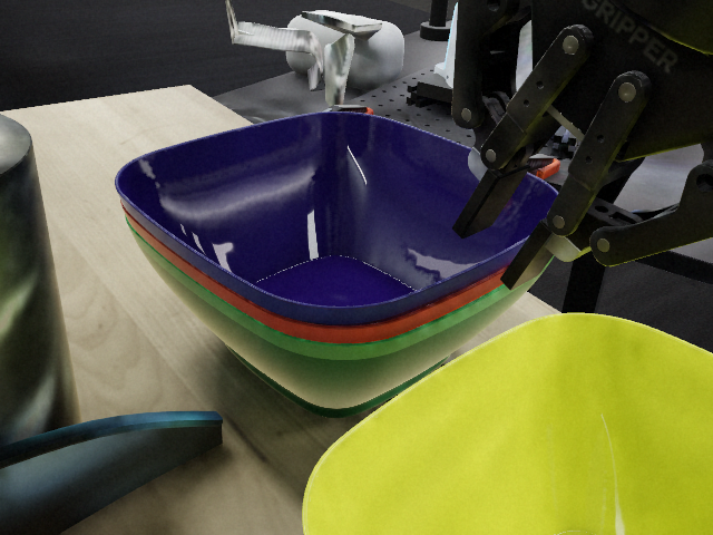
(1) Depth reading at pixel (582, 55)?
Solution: The camera sees pixel (582, 55) at a depth of 24.0 centimeters.
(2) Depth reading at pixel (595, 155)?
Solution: The camera sees pixel (595, 155) at a depth of 24.8 centimeters.
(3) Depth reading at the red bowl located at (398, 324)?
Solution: The camera sees the red bowl located at (398, 324) at a depth of 29.7 centimeters.
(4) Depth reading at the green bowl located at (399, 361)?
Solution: The camera sees the green bowl located at (399, 361) at a depth of 31.7 centimeters.
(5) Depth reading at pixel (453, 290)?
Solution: The camera sees pixel (453, 290) at a depth of 31.5 centimeters.
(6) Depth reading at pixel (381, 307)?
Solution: The camera sees pixel (381, 307) at a depth of 28.7 centimeters.
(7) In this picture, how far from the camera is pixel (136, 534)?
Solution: From the viewpoint of this photo, pixel (136, 534) is 31.0 centimeters away.
